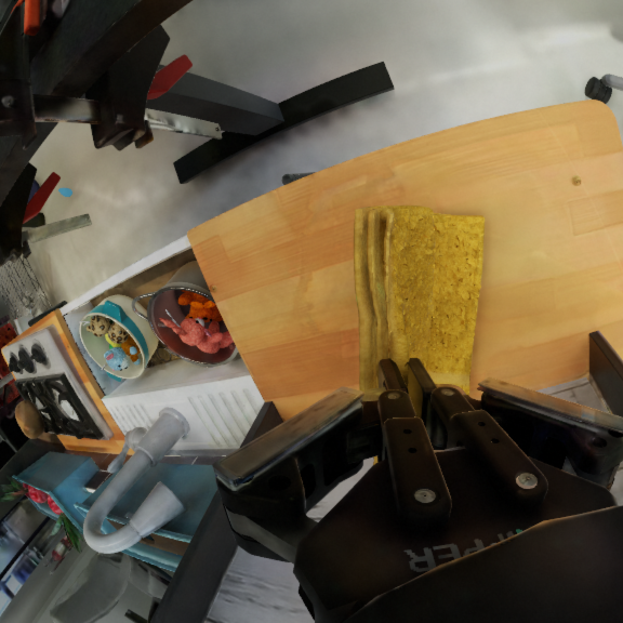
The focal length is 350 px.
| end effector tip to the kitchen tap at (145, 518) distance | 27.5 cm |
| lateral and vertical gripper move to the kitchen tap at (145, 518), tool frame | Left by 21.2 cm / down by 17.0 cm |
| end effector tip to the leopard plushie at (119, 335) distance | 43.9 cm |
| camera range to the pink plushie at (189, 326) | 38.4 cm |
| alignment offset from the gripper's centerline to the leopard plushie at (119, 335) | Left by 34.4 cm / down by 6.5 cm |
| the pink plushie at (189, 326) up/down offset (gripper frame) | Down by 3.9 cm |
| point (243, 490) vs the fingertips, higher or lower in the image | Lower |
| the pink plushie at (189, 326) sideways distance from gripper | Left by 20.5 cm |
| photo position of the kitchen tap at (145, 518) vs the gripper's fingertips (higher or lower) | Lower |
